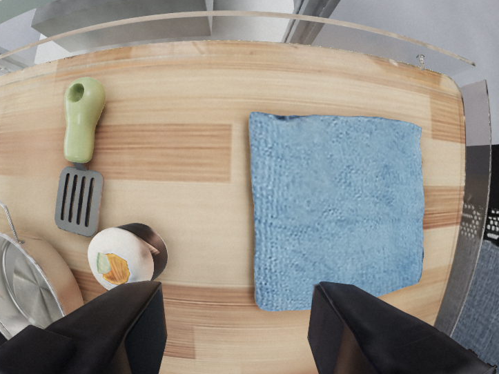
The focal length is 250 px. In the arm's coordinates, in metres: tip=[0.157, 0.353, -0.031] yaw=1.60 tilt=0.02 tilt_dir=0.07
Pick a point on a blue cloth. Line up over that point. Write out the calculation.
Blue cloth: pixel (318, 219)
Spot straight below the gripper: (235, 244)
Offset right in the image ≈ 0.042 m
Offset up in the image ≈ 0.014 m
Image right, in the arm's axes = (cos(yaw), sin(yaw)) = (cos(1.60), sin(1.60)) = (-0.029, 1.000)
Image up, in the arm's axes = (-sin(yaw), cos(yaw)) = (-1.000, -0.029)
Move = offset right * image right + offset up * image up = 0.042 * (-0.029, 1.000) + 0.014 * (-1.000, -0.029) = (-0.015, 0.042) m
Goal = tip + move = (0.157, 0.353) + (-0.015, 0.042) = (0.142, 0.395) m
Distance to move = sqrt((-0.015)^2 + 0.042^2) = 0.045 m
Already lined up (within 0.02 m)? 0.045 >= 0.02, so no
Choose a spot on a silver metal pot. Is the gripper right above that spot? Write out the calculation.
Silver metal pot: pixel (12, 297)
Spot straight below the gripper: (235, 244)
Offset right in the image ≈ -0.178 m
Offset up in the image ≈ -0.061 m
Image right, in the arm's axes = (cos(yaw), sin(yaw)) = (cos(1.60), sin(1.60)) = (-0.029, 1.000)
Image up, in the arm's axes = (-sin(yaw), cos(yaw)) = (-1.000, -0.029)
Move = offset right * image right + offset up * image up = -0.178 * (-0.029, 1.000) + (-0.061) * (-1.000, -0.029) = (0.066, -0.176) m
Goal = tip + move = (0.157, 0.353) + (0.066, -0.176) = (0.223, 0.177) m
Distance to move = sqrt(0.066^2 + (-0.176)^2) = 0.188 m
Lined up (within 0.02 m)? 0.188 >= 0.02, so no
